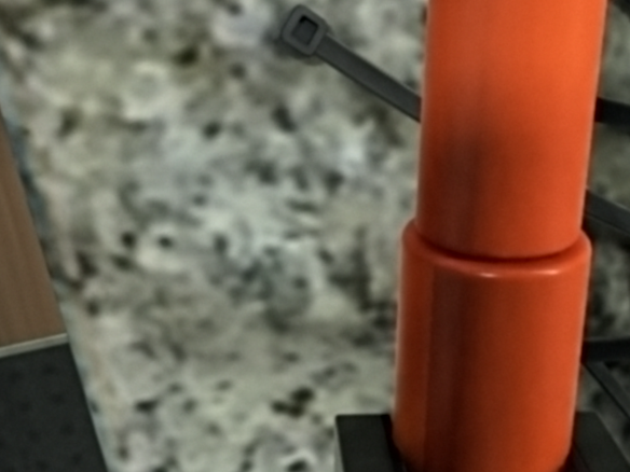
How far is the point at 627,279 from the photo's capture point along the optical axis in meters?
0.245

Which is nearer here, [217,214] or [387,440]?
[387,440]

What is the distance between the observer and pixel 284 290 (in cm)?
24.1

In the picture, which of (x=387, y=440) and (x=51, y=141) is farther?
(x=51, y=141)

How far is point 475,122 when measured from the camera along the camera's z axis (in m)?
0.137

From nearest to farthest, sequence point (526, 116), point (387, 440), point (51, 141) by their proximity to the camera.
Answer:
point (526, 116) → point (387, 440) → point (51, 141)

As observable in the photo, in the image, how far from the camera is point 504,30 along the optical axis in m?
0.132

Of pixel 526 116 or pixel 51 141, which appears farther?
pixel 51 141

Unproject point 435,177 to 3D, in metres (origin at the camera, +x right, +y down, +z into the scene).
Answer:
(0.013, -0.006, 0.142)

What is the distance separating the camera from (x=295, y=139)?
0.233 meters

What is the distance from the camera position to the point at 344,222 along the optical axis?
0.238 m

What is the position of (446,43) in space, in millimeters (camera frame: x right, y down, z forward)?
(14, -20, 136)

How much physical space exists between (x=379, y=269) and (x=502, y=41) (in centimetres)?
11.2

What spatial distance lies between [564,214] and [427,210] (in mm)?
15

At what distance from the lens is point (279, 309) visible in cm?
24.3

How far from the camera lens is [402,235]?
150 millimetres

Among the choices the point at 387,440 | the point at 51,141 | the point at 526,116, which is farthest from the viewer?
the point at 51,141

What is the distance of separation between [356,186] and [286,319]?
0.029 metres

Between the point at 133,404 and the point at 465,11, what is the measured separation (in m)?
0.136

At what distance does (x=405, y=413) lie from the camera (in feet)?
0.505

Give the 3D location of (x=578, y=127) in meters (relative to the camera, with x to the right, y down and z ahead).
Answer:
(0.028, -0.012, 0.138)

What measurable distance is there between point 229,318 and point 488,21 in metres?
0.121
